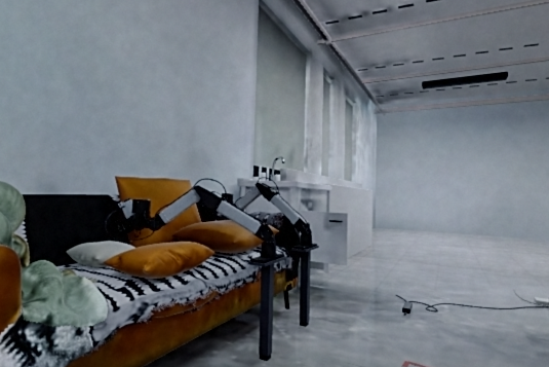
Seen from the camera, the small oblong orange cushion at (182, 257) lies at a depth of 1.2 m.
